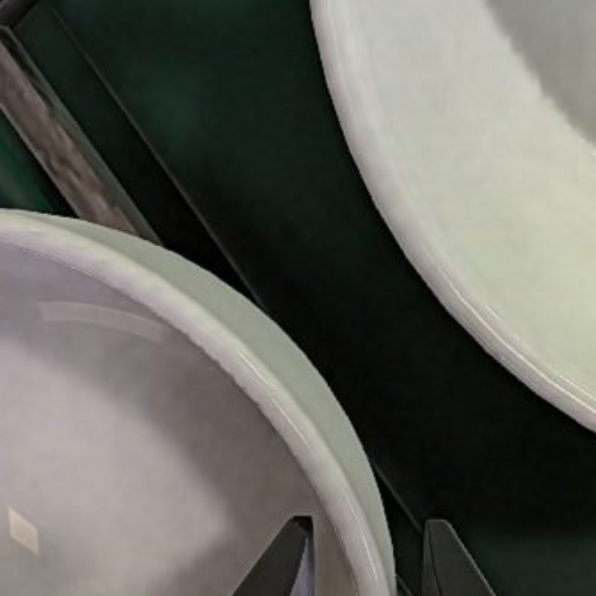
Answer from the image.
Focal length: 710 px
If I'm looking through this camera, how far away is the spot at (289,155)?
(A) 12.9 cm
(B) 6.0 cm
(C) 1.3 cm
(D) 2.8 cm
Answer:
A
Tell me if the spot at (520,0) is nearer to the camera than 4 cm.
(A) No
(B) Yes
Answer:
A
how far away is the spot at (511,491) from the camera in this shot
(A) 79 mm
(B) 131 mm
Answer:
B
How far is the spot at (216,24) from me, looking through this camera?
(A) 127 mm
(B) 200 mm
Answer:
A
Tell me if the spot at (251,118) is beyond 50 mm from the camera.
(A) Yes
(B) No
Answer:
A
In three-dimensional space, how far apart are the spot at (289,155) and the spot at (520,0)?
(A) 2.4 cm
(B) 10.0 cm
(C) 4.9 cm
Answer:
C
